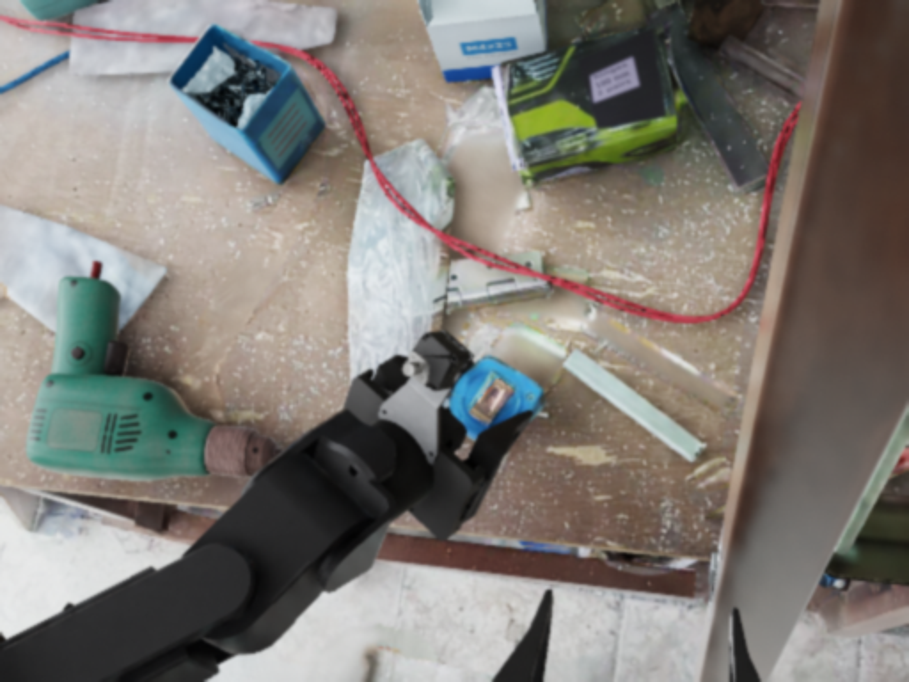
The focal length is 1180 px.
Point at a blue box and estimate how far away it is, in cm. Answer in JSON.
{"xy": [263, 123], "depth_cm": 83.7}
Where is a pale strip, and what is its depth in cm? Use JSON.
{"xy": [584, 372], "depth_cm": 82.1}
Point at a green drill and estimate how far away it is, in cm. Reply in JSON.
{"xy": [77, 434], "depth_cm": 81.6}
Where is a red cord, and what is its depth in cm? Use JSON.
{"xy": [771, 178], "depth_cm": 83.1}
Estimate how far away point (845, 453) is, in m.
0.46
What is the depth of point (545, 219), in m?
0.86
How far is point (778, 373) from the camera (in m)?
0.40
